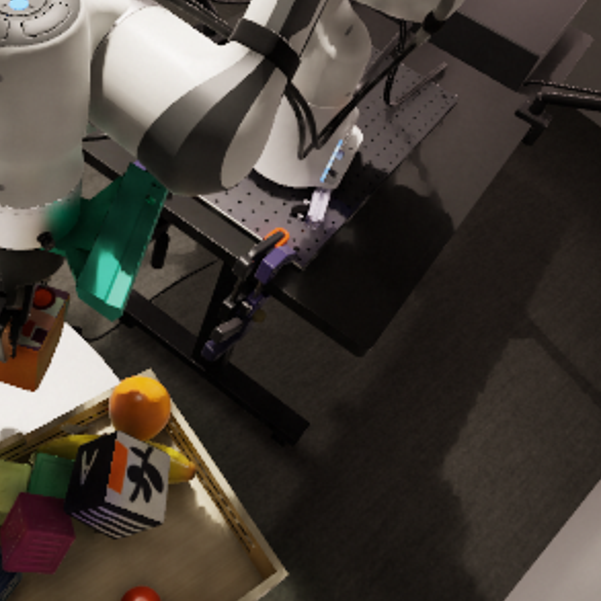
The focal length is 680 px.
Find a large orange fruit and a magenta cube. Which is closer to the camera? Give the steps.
Large orange fruit: at (140, 396), depth ~ 75.7 cm
Magenta cube: at (25, 530), depth ~ 64.2 cm
Compare the depths: 64.2 < 75.7
Answer: magenta cube
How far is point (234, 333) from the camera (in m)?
0.983
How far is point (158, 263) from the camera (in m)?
1.181
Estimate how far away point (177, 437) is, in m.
0.820
